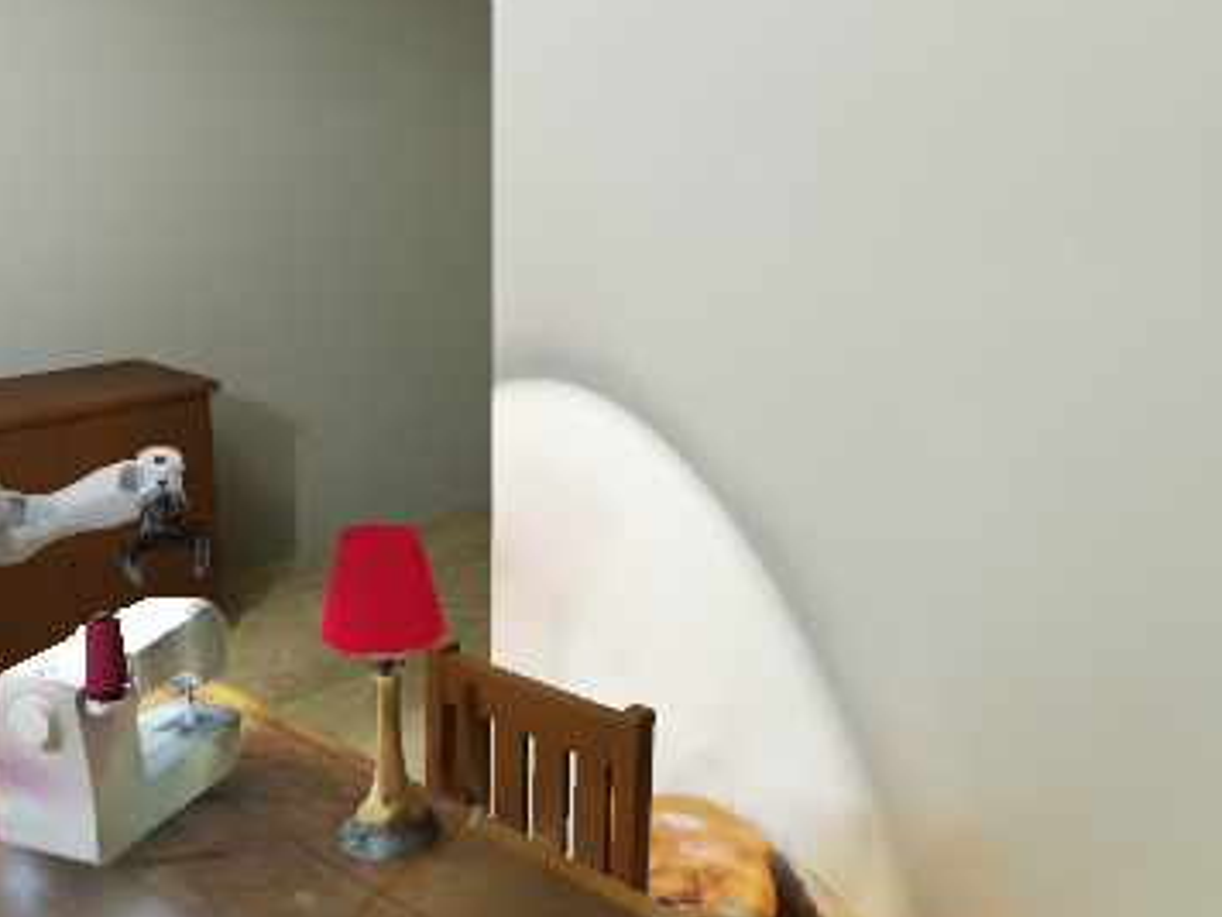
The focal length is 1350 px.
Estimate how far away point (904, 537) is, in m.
2.178
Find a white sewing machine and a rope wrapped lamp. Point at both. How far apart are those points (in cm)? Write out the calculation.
White sewing machine: pixel (166, 757), depth ≈ 198.0 cm
Rope wrapped lamp: pixel (396, 819), depth ≈ 192.4 cm
Difference across the image ≈ 35.9 cm
Depth difference = 198.0 − 192.4 = 5.6 cm
Total distance = √(difference across the image² + depth difference²) = √(35.9² + 5.6²) = 36.3 cm
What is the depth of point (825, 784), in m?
2.363
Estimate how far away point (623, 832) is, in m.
1.921
